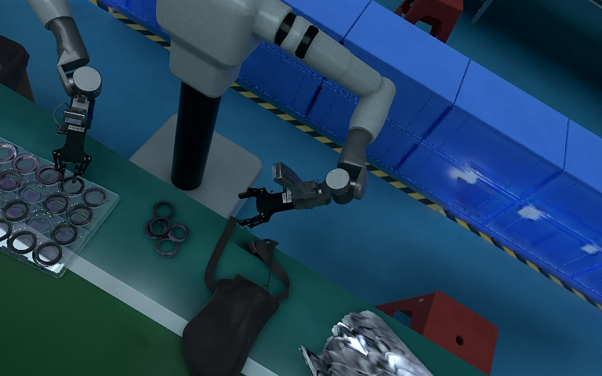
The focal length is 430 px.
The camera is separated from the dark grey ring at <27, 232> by 1.055 meters.
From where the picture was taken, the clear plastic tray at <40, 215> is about 1.095 meters away.
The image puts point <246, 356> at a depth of 1.051 meters.
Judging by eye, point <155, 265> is 1.124 meters from the camera.
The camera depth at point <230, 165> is 1.911 meters.
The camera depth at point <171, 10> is 1.065 meters.
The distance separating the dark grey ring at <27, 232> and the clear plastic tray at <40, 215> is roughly 0.056 meters.
